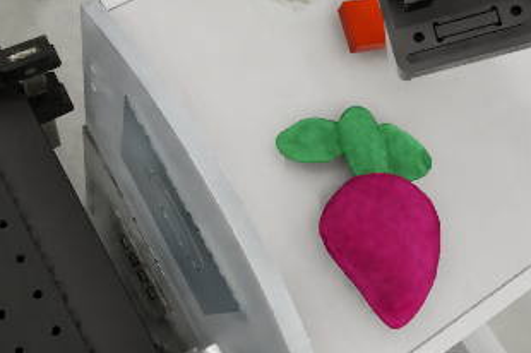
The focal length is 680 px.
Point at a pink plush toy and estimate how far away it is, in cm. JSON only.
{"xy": [372, 223], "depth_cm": 32.2}
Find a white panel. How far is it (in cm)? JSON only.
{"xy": [163, 160], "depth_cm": 35.9}
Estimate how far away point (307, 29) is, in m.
0.395
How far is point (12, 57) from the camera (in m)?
0.449
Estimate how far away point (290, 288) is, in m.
0.341
